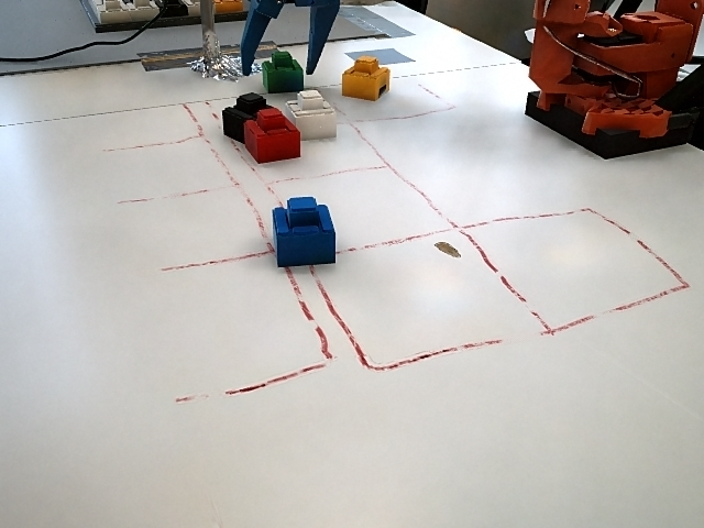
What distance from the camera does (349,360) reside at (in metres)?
0.333

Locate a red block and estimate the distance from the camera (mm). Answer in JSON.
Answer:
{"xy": [267, 128], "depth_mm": 512}

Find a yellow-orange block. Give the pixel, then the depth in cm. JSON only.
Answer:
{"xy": [355, 78], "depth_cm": 62.5}

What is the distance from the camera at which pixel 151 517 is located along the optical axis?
258 mm

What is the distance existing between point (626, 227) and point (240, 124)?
27.8 centimetres

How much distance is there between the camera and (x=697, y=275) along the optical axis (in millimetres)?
400

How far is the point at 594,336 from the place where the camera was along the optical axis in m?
0.352

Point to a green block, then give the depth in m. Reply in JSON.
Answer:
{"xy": [283, 78], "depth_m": 0.636}

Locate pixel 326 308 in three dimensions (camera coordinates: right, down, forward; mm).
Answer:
(-13, 22, 367)

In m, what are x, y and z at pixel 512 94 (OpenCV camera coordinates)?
(0.143, -0.151, 0.651)

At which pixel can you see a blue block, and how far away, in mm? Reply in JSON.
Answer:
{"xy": [299, 222], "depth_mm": 396}

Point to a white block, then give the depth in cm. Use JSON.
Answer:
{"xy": [318, 113], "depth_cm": 54.4}

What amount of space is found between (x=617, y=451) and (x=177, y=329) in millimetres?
203

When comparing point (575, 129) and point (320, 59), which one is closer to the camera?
point (575, 129)

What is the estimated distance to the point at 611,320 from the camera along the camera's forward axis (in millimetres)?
363

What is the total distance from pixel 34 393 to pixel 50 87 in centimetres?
42.1

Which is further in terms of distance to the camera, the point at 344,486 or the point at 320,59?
the point at 320,59

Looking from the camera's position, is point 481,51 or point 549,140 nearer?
point 549,140

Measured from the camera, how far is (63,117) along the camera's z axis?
23.17 inches

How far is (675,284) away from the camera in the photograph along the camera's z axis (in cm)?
39.2

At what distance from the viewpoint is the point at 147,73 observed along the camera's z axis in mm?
689

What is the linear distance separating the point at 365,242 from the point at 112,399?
173 mm
